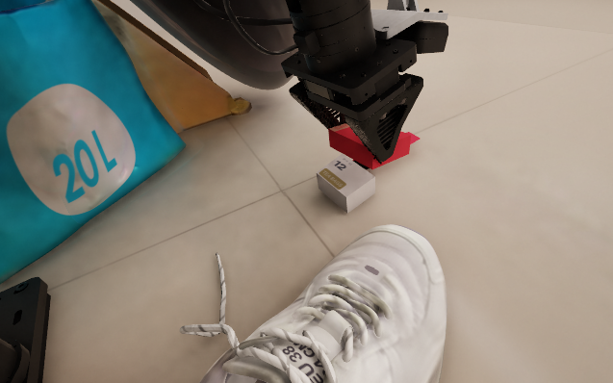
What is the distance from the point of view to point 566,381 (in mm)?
192

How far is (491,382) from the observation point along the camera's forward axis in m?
0.20

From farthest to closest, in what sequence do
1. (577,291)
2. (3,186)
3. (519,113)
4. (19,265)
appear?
(519,113) → (19,265) → (3,186) → (577,291)

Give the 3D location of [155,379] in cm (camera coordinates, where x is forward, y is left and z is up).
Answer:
(22.9, 11.3, -14.1)

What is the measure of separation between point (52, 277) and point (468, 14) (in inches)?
45.72

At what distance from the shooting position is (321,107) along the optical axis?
0.987 feet

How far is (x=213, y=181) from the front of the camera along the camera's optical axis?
42.3cm

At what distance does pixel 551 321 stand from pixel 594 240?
4.04 inches

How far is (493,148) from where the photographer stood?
0.39 m

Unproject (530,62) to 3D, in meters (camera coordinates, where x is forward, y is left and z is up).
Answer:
(0.586, -0.433, 0.250)

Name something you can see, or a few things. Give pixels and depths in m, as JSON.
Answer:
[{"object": "white printed carton", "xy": [344, 184], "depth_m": 0.336}, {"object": "white shoelace", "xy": [195, 329], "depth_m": 0.181}]

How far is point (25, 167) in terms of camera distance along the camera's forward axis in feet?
0.98

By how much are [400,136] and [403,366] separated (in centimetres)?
20.2

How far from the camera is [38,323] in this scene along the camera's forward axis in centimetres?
26.1

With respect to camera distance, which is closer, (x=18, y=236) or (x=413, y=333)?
(x=413, y=333)

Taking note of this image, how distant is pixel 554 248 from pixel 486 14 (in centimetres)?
91.0

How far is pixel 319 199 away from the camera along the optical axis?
0.36 meters

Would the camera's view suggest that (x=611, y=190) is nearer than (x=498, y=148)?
Yes
